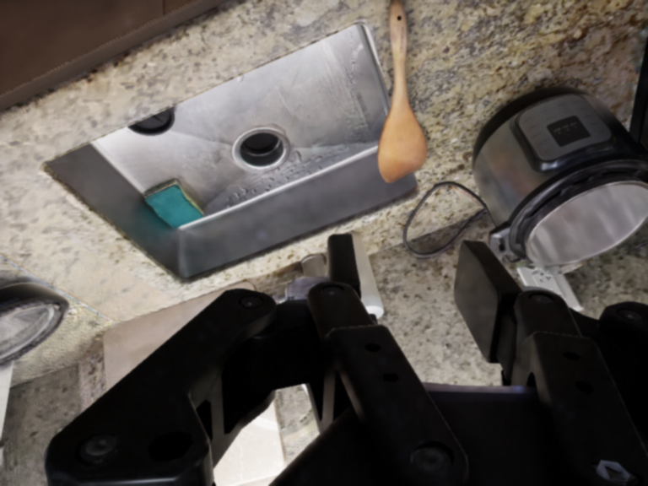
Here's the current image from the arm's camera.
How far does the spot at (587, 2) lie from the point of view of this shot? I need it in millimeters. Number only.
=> 736
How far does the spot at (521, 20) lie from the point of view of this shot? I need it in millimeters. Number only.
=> 738
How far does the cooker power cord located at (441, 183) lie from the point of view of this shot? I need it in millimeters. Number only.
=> 963
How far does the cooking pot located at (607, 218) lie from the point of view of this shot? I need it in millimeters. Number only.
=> 874
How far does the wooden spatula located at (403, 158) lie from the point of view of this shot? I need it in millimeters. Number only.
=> 891
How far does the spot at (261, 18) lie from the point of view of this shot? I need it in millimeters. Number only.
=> 664
